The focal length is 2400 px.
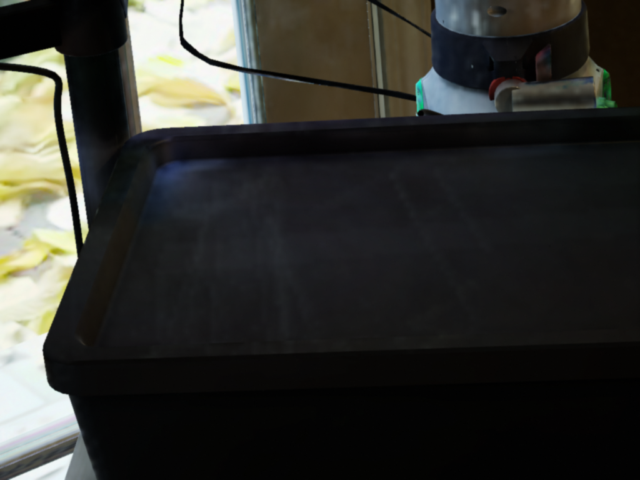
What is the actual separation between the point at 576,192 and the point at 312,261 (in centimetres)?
18.5

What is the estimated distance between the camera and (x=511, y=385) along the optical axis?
1.357 meters

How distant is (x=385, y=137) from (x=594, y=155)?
0.467ft

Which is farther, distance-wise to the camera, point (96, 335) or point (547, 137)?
point (547, 137)

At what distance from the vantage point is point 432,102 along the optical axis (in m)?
1.813

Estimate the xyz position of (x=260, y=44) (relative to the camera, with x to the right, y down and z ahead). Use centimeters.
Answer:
(-5.7, -18.9, 231.6)

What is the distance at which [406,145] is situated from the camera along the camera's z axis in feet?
5.334

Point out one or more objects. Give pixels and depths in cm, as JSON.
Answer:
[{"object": "storage box lid", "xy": [184, 248], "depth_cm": 152.1}]

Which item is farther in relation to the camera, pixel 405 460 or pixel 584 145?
pixel 584 145

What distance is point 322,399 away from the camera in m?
1.372

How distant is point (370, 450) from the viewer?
1.390 meters

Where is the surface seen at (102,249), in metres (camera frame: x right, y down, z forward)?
(-0.135, 0.006, 1.493)

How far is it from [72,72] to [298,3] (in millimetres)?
734

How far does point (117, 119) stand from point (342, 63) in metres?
0.769

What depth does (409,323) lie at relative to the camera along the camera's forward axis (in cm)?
140.5

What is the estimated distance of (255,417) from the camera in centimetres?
138.2

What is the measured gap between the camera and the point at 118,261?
1500 mm

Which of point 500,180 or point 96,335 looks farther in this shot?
point 500,180
